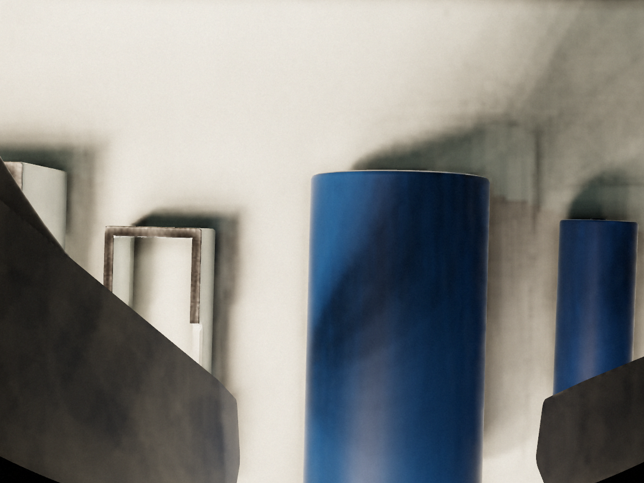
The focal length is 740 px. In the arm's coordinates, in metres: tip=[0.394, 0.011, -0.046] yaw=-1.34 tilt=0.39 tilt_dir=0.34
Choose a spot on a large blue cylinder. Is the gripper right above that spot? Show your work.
Large blue cylinder: pixel (385, 361)
Where the gripper would land: (386, 416)
Gap right in the image ≈ 0.000 m
Gap up in the image ≈ 0.008 m
Image right, in the arm's axes = (cos(yaw), sin(yaw)) = (cos(-1.34), sin(-1.34)) = (0.229, -0.973)
Image up, in the arm's axes = (-sin(yaw), cos(yaw)) = (0.973, 0.229)
Move = gap right * image right + gap up * image up = 0.000 * (0.229, -0.973) + 0.008 * (0.973, 0.229) = (0.008, 0.002) m
Target = tip + move = (0.394, 0.011) + (0.008, 0.002) = (0.402, 0.013) m
Length of the move = sqrt(0.008^2 + 0.002^2) = 0.008 m
Lined up (within 0.02 m)? 0.008 < 0.02, so yes
